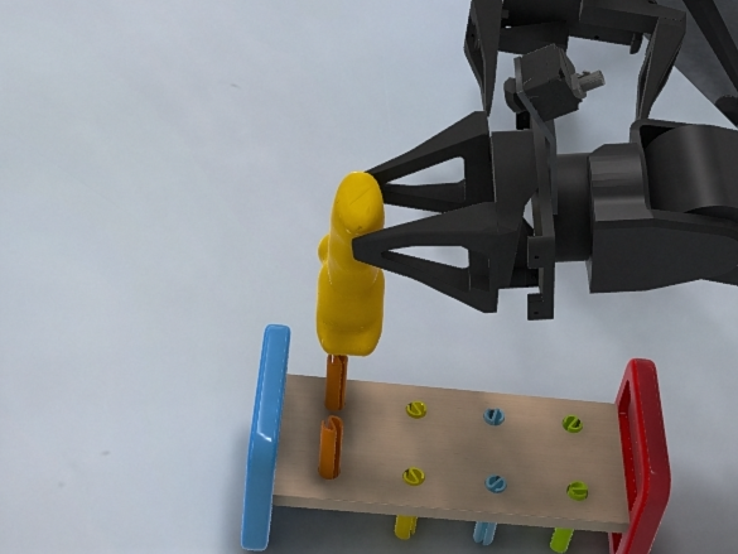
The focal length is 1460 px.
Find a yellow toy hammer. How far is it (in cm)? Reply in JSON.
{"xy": [341, 309], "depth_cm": 79.5}
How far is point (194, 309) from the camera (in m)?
0.979
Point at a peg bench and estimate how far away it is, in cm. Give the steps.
Position in the image: (472, 446)
Edge pixels: (249, 436), (669, 468)
Size in the image = sqrt((669 - 249)^2 + (468 - 436)^2) = 421 px
Actual size ≈ 23.3 cm
Distance from the camera = focal length * actual size / size in the image = 1460 * 23.3 / 421 = 80.8 cm
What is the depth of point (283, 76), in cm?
119.0
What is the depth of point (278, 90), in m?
1.175
